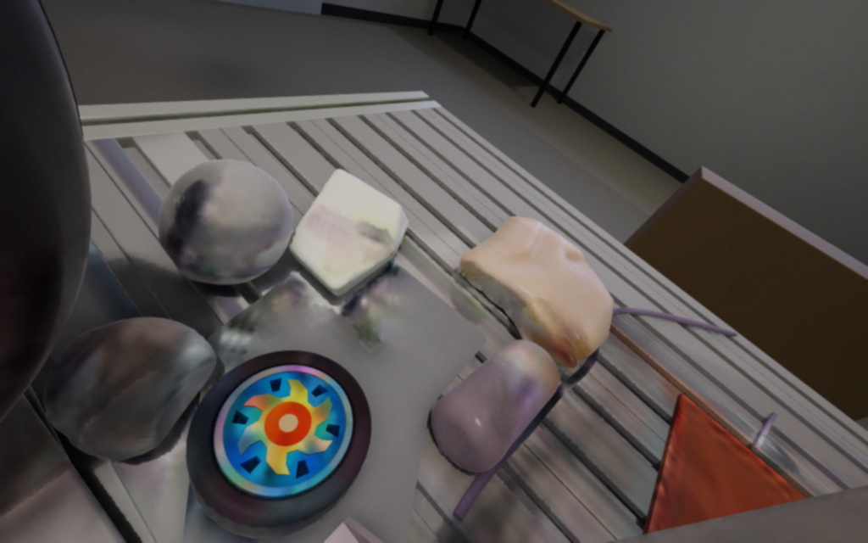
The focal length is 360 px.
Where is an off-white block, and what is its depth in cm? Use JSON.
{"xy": [343, 249], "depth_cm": 22.3}
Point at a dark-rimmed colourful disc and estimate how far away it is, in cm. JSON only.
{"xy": [300, 452], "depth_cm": 14.2}
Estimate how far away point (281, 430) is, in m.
0.143
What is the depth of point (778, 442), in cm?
29.8
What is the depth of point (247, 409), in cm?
14.5
